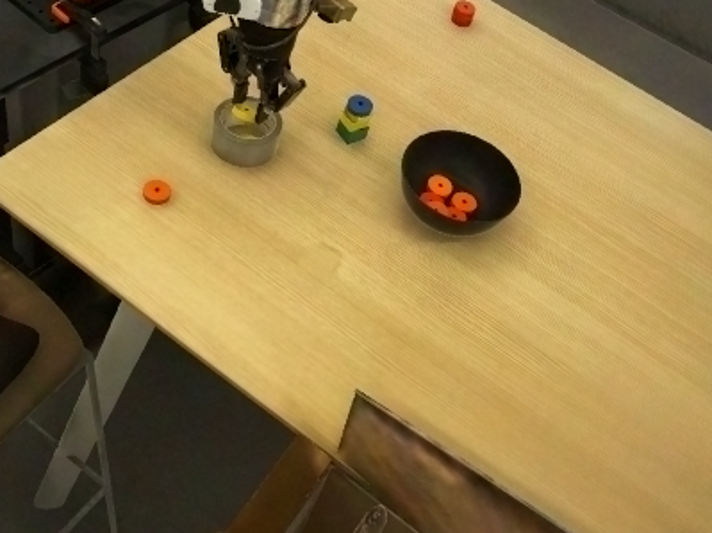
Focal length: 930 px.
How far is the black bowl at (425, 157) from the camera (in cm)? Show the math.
Real span: about 17.4 cm
Edges: (414, 139), (499, 224)
Apparent span = sqrt((499 - 414)^2 + (224 - 139)^2) = 120 px
Distance from the camera = focal length * real span / apparent span = 930 * 17.4 / 120 = 134.8 cm
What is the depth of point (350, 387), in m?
1.106
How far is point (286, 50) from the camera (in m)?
1.158
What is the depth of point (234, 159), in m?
1.279
